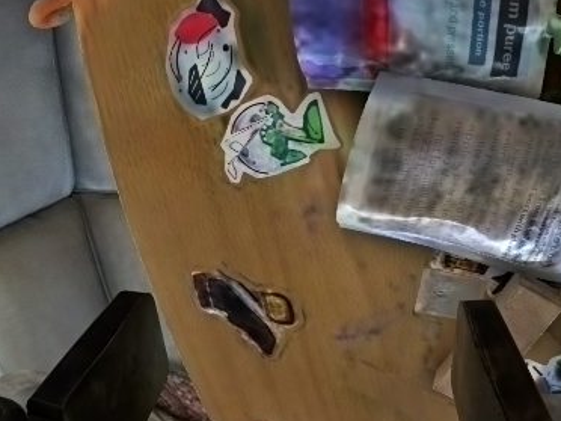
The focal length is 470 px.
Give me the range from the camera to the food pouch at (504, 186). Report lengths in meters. approximately 0.163 m
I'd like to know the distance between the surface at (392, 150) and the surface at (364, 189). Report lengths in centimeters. approximately 1.9 cm
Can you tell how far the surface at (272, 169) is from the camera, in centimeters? approximately 22.9 cm
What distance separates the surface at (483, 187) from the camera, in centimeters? approximately 16.6 cm
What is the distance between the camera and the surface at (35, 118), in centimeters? approximately 96.3 cm
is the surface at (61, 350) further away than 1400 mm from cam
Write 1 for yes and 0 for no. 0
